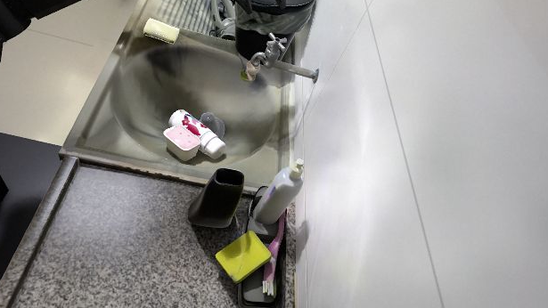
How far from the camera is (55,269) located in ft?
2.10

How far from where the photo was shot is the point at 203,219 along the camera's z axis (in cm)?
71.0

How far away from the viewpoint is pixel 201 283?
703 mm

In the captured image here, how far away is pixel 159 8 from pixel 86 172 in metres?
0.69

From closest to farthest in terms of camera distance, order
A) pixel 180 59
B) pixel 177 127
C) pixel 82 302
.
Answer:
1. pixel 82 302
2. pixel 177 127
3. pixel 180 59

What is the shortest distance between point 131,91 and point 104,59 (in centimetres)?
122.6

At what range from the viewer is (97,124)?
2.780ft

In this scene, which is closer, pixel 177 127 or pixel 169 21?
pixel 177 127

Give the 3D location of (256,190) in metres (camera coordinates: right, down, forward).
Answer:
(-0.044, 0.089, 0.854)

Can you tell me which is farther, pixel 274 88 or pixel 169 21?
pixel 169 21

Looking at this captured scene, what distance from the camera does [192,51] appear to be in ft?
3.73

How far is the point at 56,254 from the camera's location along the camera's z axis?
2.153 feet

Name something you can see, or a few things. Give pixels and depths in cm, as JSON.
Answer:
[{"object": "yellow sponge", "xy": [237, 264], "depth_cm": 68.1}, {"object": "black tapered container", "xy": [220, 201], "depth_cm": 66.9}, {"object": "white detergent bottle", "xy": [282, 191], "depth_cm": 66.1}, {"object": "pink brush", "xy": [265, 285], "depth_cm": 69.0}]

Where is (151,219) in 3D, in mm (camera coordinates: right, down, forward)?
(-266, 142, 750)

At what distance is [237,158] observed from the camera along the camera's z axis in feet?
3.45

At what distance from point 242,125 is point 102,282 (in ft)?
2.11

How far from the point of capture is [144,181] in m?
0.80

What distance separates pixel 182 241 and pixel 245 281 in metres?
0.16
